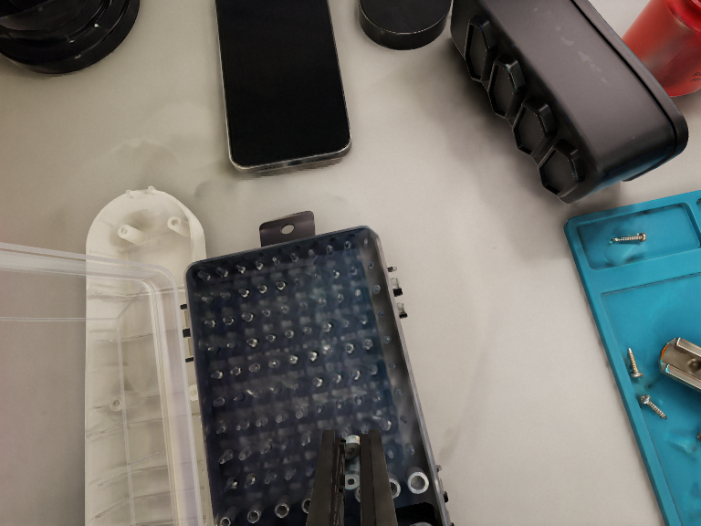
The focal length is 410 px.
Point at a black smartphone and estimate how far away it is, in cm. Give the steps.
Pixel: (262, 109)
Endpoints: (222, 88), (341, 76)
Span in the image = √((341 - 222)² + (88 - 76)²) = 120 px
True span ≈ 7.1 cm
Depth = focal length × true span / span in the image = 410 × 7.1 / 120 = 24.3 cm
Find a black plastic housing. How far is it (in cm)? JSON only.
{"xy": [525, 57], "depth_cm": 18.7}
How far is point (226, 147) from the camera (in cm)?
24.3
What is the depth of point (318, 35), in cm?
24.6
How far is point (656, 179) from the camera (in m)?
0.224
